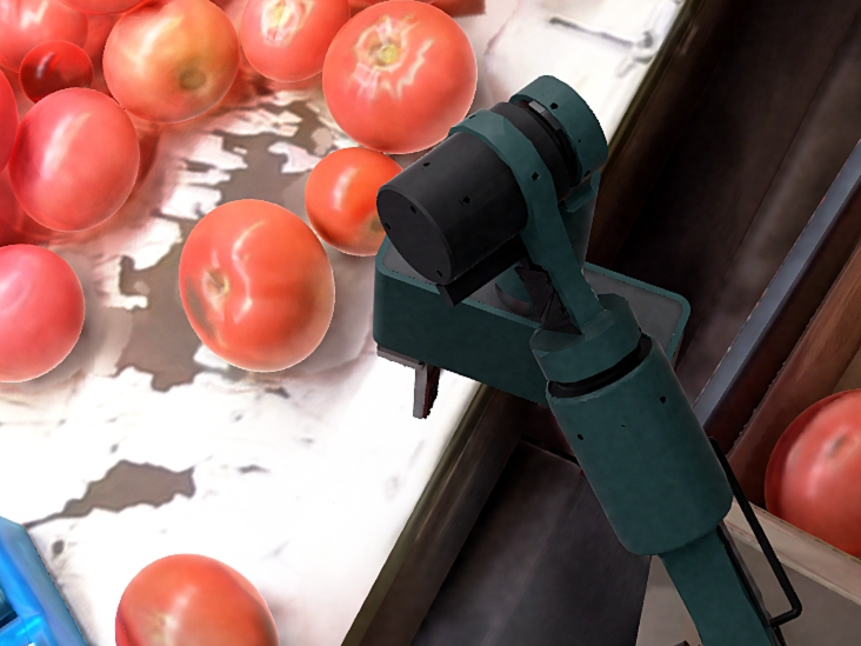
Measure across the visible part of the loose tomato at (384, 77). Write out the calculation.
Actual size ~ 8.8 cm
Opposite edges: (322, 77), (477, 77)
Size in the image = 477 - 322 = 155 px
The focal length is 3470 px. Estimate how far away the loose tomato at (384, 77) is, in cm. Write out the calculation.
Distance from the camera = focal length * actual size / size in the image = 3470 * 8.8 / 155 = 197.0 cm
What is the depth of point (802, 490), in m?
1.865
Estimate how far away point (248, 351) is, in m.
1.929
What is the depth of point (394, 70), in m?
1.942
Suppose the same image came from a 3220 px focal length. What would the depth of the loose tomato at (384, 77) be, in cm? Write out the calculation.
Distance from the camera = focal length * actual size / size in the image = 3220 * 8.8 / 155 = 182.8 cm
